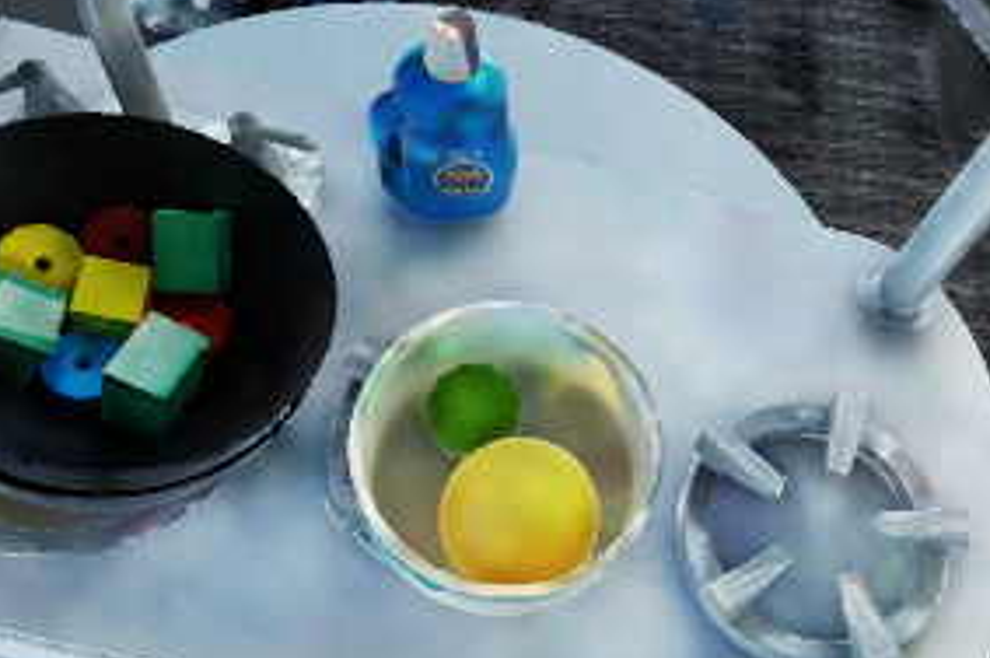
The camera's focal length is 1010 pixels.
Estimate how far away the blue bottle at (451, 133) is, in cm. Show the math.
True size ≈ 7.0 cm
Edges: (367, 133), (517, 133)
Size in the image = 517 - 367 = 150 px
Distance from the camera = focal length · true size / size in the image = 1010 · 7.0 / 150 = 47.1 cm
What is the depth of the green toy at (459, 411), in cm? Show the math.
True size ≈ 4.1 cm
Edges: (426, 426), (516, 388)
Size in the image = √((516 - 426)² + (426 - 388)²) = 98 px
Distance from the camera = focal length · true size / size in the image = 1010 · 4.1 / 98 = 42.3 cm
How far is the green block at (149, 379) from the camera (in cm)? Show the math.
True size ≈ 5.0 cm
Edges: (119, 426), (186, 325)
Size in the image = √((186 - 119)² + (426 - 325)²) = 121 px
Distance from the camera = focal length · true size / size in the image = 1010 · 5.0 / 121 = 41.7 cm
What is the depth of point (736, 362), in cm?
52.4
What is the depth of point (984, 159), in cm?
43.7
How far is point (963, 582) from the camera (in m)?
0.491
